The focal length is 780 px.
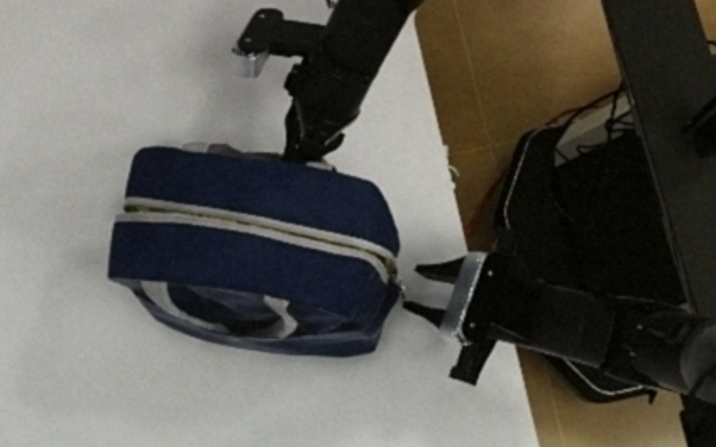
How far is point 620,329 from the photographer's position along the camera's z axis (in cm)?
59.0

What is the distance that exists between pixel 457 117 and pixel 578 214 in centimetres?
38.4

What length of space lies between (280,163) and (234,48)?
0.328 feet

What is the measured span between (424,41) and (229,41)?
2.894 ft

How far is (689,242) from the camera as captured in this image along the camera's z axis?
32.14 inches

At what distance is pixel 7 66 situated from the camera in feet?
2.937

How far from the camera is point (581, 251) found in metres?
1.389

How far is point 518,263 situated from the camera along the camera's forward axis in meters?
0.667

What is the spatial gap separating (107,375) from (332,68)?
1.332 ft

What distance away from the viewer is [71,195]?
2.808 feet

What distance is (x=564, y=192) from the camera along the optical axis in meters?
1.418

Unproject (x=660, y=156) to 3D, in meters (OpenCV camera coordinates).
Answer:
(0.327, -0.071, 0.840)

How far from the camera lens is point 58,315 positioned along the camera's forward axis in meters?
0.826

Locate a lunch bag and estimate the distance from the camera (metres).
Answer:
(210, 280), 0.605 metres

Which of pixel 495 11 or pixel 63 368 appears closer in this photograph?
pixel 63 368

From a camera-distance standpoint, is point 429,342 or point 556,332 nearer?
point 556,332

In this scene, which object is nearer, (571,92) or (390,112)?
(390,112)

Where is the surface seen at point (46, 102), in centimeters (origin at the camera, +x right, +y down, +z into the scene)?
(-34.7, -13.4, 88.2)
